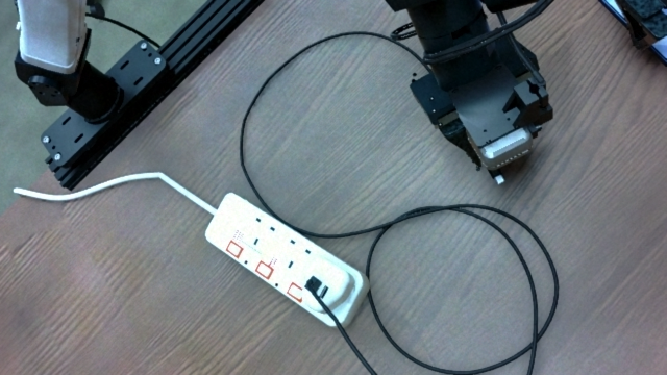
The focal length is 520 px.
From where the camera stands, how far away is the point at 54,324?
0.67 metres

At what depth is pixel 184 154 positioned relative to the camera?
0.69 metres

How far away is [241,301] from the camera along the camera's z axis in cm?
59.9

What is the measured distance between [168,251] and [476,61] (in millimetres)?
434

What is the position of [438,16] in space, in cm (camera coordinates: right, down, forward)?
(8.2, -13.4, 40.7)

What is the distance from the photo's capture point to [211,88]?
2.360 feet

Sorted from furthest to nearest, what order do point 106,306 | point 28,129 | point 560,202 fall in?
point 28,129
point 106,306
point 560,202

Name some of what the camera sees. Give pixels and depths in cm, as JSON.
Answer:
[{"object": "white cord", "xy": [18, 192], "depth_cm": 75.1}, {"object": "black charging cable", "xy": [416, 213], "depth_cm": 55.8}]

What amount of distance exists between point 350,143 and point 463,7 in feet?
0.82

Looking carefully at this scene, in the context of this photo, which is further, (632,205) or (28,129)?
(28,129)

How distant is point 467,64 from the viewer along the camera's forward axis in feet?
1.42

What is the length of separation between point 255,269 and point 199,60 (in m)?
0.33

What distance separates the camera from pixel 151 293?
2.097 feet

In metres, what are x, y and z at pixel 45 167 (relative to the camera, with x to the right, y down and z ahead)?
(-0.994, -0.070, 1.795)

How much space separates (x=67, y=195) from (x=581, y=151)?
0.66m

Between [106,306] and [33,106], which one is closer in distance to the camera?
[106,306]

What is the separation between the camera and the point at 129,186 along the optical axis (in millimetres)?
705

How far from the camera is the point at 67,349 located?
2.131 ft
